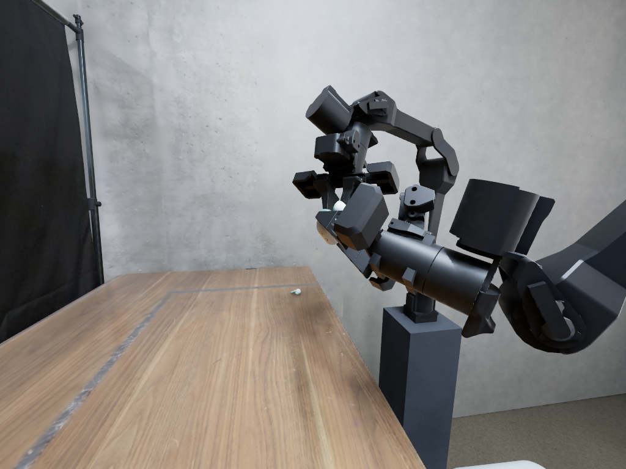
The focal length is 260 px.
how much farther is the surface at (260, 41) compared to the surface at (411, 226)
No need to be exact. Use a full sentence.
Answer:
The surface at (260, 41) is farther from the camera than the surface at (411, 226) by 68 cm.
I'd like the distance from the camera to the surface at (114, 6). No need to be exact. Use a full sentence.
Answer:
The distance from the camera to the surface at (114, 6) is 88 cm.
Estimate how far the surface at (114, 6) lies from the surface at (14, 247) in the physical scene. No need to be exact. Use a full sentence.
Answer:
In the real scene, the surface at (14, 247) and the surface at (114, 6) are separated by 85 cm, point to point.
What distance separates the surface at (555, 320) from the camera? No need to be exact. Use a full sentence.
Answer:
The scene depth at the surface at (555, 320) is 21 cm.
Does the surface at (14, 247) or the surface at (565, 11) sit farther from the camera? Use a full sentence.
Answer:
Between the surface at (14, 247) and the surface at (565, 11), the greater distance from the camera belongs to the surface at (565, 11).
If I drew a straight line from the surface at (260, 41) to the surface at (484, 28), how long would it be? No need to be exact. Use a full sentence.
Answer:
The surface at (260, 41) and the surface at (484, 28) sit about 95 cm from each other.
